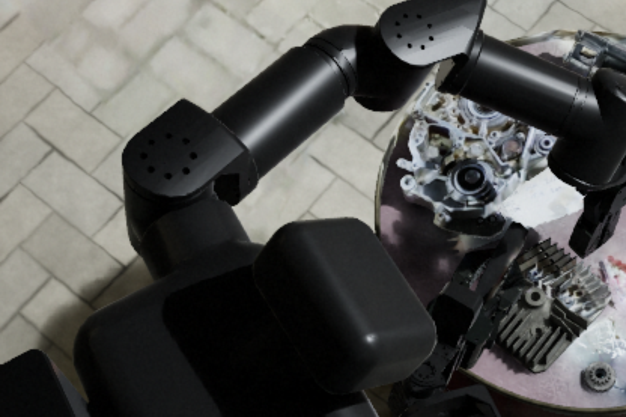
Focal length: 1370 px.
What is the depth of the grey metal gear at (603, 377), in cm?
174.4
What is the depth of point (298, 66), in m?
1.41
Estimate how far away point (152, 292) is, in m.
1.23
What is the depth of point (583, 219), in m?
1.74
